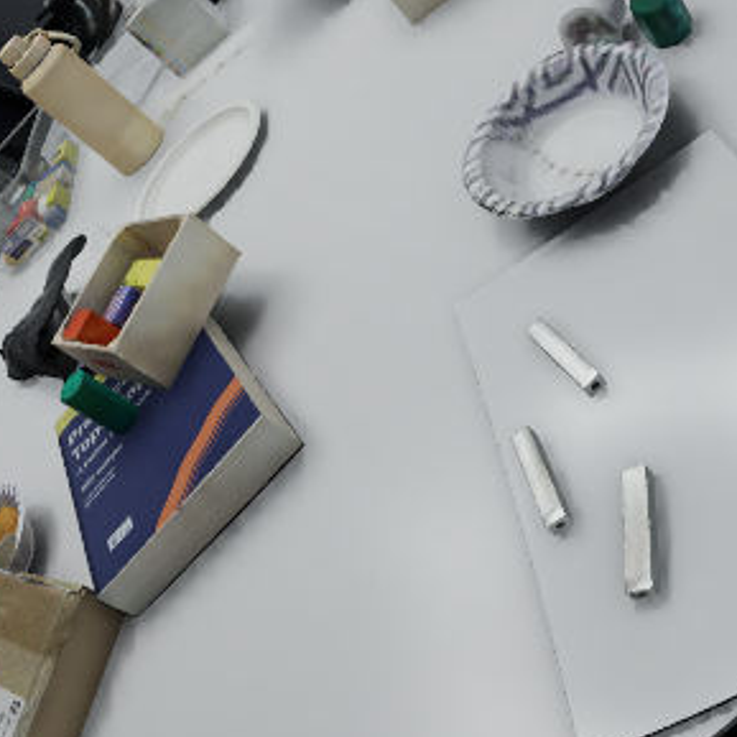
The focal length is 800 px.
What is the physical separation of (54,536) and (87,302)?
222 millimetres

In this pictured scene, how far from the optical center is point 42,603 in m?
0.538

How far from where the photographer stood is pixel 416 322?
1.783 feet

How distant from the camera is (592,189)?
0.446m

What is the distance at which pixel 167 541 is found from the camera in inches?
21.06

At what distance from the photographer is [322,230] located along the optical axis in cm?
68.1

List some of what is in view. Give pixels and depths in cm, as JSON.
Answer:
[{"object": "blue book", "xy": [182, 439], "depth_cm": 56.4}, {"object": "clear plastic bin", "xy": [21, 205], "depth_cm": 111.7}, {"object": "empty patterned bowl", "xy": [577, 128], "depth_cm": 53.6}]

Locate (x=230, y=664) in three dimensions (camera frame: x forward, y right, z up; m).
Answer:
(0.478, -0.082, -0.188)

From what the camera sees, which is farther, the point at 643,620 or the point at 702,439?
the point at 702,439

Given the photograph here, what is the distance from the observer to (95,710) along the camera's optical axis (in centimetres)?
52.8

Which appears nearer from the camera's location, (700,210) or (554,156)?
(700,210)

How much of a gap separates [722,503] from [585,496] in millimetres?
72

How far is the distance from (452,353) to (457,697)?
0.217 meters

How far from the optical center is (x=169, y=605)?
544mm

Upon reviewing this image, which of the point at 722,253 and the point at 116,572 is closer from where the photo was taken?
the point at 722,253

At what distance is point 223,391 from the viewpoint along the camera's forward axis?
562 mm

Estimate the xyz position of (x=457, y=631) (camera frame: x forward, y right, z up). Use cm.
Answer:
(39.8, 4.8, -13.5)

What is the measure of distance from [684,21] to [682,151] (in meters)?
0.121
